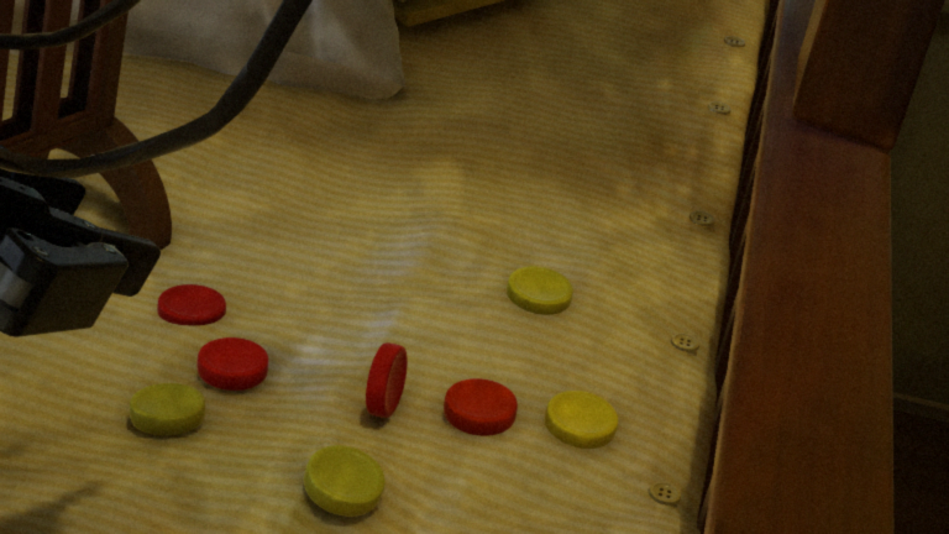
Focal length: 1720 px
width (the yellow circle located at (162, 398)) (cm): 3.1
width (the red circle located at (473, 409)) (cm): 3.2
